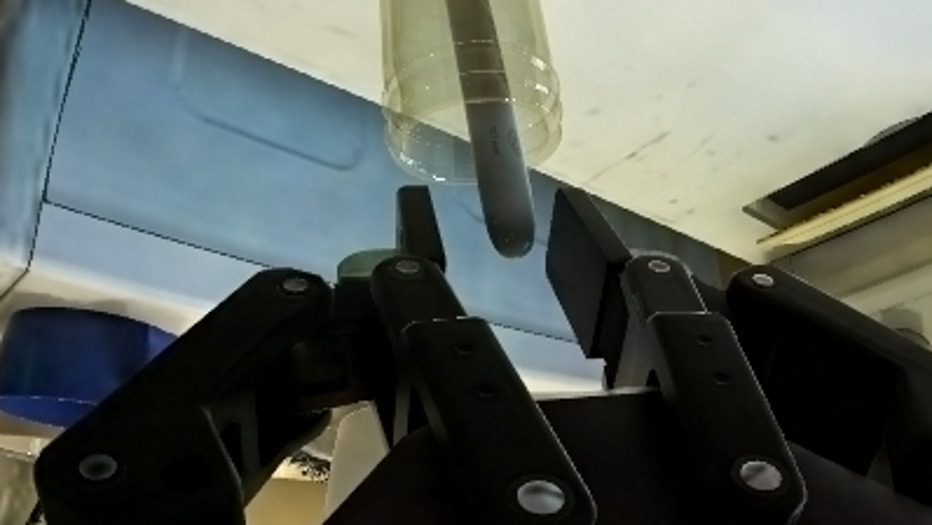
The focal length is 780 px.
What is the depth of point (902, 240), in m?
0.456
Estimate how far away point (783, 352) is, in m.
0.124
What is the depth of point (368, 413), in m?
0.572
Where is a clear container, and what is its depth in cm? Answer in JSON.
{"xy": [467, 10], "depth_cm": 18.4}
